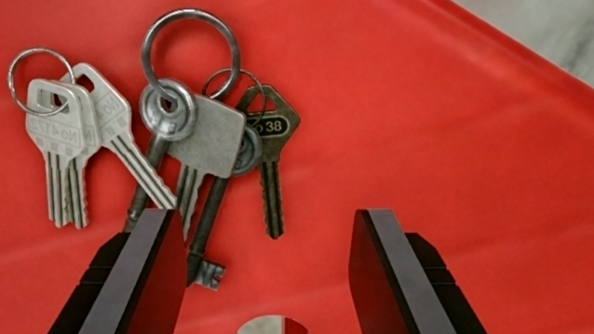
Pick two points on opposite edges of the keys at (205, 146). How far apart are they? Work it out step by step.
Real size: about 4.8 cm
Opposite edges: (150, 164), (299, 117)
Apparent size = sqrt((299 - 150)^2 + (164 - 117)^2) = 156 px
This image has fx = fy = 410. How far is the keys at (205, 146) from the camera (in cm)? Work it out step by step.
Distance from the camera = focal length * real size / apparent size = 410 * 4.8 / 156 = 12.6 cm
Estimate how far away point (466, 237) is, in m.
0.146
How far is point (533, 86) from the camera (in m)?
0.124
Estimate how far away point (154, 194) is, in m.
0.129
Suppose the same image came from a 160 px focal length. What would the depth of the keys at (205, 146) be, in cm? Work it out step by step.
Distance from the camera = focal length * real size / apparent size = 160 * 4.8 / 156 = 4.9 cm
